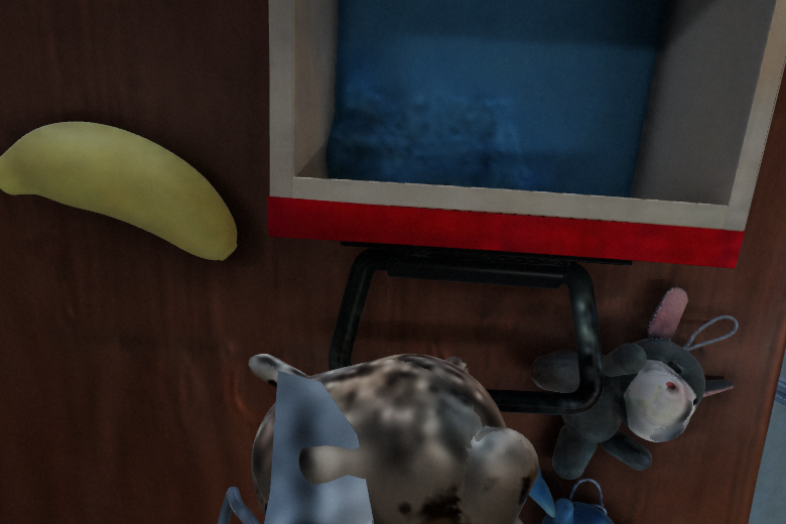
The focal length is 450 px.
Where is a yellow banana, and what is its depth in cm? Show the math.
Location: (124, 182)
Edge pixels: (109, 216), (136, 135)
Size in the image = sqrt((136 - 109)^2 + (216 - 135)^2) = 85 px
Real size: about 3.2 cm
Distance from the camera = focal length * real size / size in the image = 450 * 3.2 / 85 = 16.9 cm
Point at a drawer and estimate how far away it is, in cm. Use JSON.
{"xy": [729, 89], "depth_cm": 10.7}
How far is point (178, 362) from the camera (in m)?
0.209
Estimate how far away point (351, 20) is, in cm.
14.0
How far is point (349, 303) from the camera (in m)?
0.153
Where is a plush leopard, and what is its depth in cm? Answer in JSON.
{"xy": [388, 482], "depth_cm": 6.5}
